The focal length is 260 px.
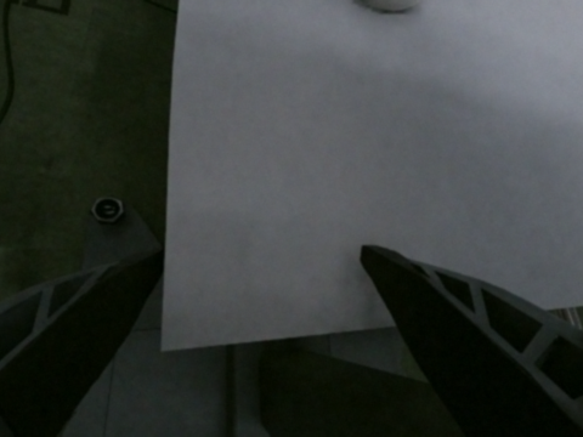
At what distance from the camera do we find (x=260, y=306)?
9.8cm

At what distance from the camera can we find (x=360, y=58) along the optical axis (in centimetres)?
17.5

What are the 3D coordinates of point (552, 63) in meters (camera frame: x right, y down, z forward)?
(0.263, -0.158, 0.294)

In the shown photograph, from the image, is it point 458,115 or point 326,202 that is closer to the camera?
point 326,202

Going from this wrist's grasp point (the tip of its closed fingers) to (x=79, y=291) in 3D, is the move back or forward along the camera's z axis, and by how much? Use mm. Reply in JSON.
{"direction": "back", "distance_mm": 46}

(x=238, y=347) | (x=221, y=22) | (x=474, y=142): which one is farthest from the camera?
(x=238, y=347)

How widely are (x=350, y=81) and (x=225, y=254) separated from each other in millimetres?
131

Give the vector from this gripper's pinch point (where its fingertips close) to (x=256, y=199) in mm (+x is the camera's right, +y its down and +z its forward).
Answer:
(-4, -28, 3)

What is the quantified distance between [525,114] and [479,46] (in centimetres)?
7.2

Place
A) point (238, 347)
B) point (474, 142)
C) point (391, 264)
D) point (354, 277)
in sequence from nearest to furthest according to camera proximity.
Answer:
point (391, 264), point (354, 277), point (474, 142), point (238, 347)

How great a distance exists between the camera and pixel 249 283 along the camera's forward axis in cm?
9.9

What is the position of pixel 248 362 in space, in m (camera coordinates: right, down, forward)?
(-0.088, 0.281, 0.504)

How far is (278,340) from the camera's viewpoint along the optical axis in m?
0.541

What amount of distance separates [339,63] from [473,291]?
5.86 inches

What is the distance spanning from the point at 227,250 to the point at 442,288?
0.230 ft

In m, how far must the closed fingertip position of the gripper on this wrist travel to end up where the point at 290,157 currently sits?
0.053

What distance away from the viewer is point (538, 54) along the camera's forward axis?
0.290 metres

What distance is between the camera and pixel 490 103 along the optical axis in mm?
217

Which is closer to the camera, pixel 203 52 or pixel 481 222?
pixel 203 52

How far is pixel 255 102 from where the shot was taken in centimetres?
13.0

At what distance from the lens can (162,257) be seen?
0.101 meters

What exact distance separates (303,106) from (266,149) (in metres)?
0.038

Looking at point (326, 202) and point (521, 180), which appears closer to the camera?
point (326, 202)

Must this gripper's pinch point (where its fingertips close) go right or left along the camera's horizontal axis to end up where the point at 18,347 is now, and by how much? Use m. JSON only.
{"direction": "left", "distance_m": 0.041}

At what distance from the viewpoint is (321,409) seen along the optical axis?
28.2 centimetres

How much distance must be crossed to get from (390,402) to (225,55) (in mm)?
292

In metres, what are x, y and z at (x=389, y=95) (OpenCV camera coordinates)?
(0.060, -0.078, 0.173)
